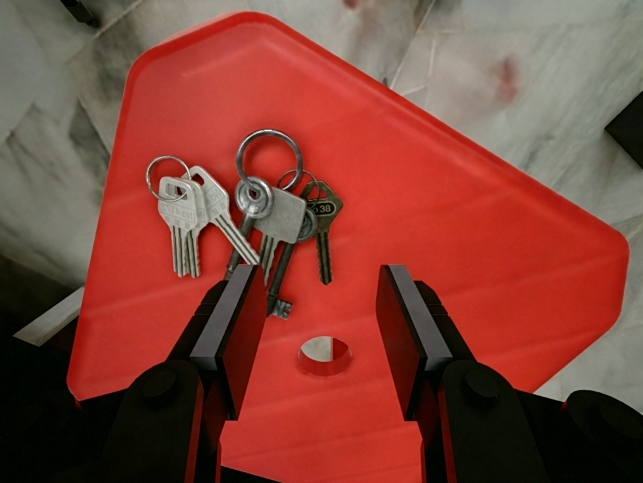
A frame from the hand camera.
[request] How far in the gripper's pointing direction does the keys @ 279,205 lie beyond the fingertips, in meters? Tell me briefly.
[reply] To be level with the keys @ 279,205, the gripper must still advance 0.05 m.
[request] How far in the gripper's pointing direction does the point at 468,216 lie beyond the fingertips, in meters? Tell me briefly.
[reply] To be level with the point at 468,216, the gripper must still advance 0.05 m.
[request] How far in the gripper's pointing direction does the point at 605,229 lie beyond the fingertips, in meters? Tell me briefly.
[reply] To be level with the point at 605,229, the gripper must still advance 0.05 m.
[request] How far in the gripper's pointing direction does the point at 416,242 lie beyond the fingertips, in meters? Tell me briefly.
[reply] To be level with the point at 416,242, the gripper must still advance 0.05 m.
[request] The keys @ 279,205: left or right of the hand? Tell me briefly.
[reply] In this image, the keys @ 279,205 sits on the gripper's left.
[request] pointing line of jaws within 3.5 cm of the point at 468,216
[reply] nope
